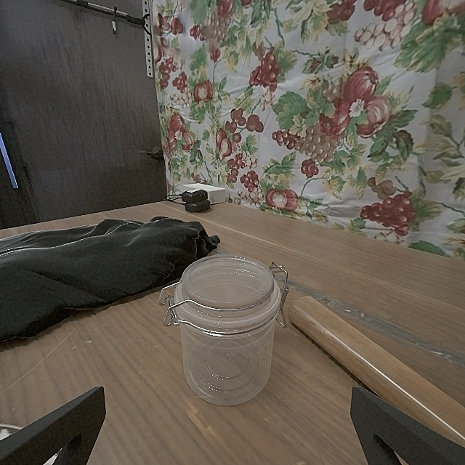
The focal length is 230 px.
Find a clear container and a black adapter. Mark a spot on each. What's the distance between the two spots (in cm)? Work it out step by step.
Clear container: pixel (227, 324), depth ~ 14.1 cm
Black adapter: pixel (198, 194), depth ~ 62.3 cm
Difference across the image ~ 18.2 cm
Depth difference = 62.3 - 14.1 = 48.2 cm
Total distance = sqrt(difference across the image**2 + depth difference**2) = sqrt(18.2**2 + 48.2**2) = 51.5 cm
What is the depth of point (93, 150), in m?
1.594
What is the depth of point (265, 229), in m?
0.518
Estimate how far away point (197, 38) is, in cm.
67.8
